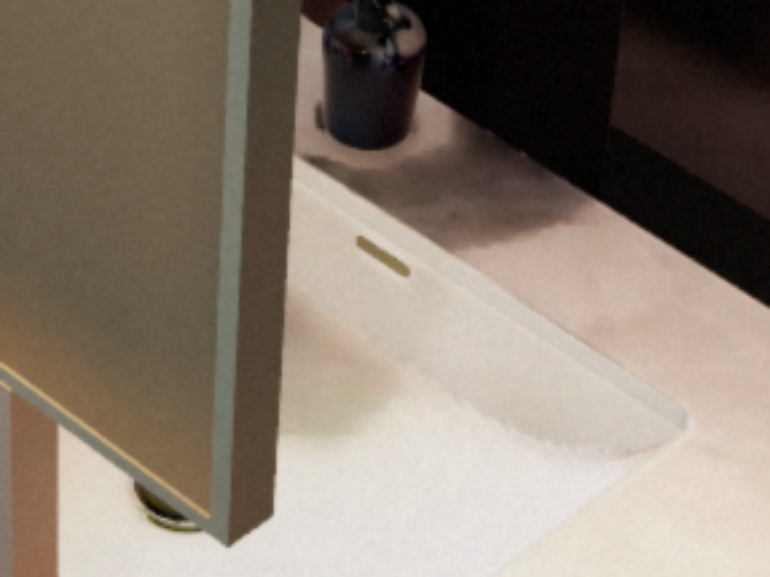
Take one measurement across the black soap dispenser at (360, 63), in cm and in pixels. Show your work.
Physical size ≈ 6.6 cm
Opposite edges: (321, 63), (423, 63)
Size in the image = 423 − 321 = 102 px
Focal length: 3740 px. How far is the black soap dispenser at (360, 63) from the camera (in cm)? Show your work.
Distance from the camera = focal length × physical size ÷ size in the image = 3740 × 6.6 ÷ 102 = 242.0 cm
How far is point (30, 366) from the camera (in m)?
1.91
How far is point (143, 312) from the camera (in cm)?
181.6
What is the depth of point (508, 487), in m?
2.39
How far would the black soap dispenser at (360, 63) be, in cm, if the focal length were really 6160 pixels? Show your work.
Distance from the camera = focal length × physical size ÷ size in the image = 6160 × 6.6 ÷ 102 = 398.6 cm
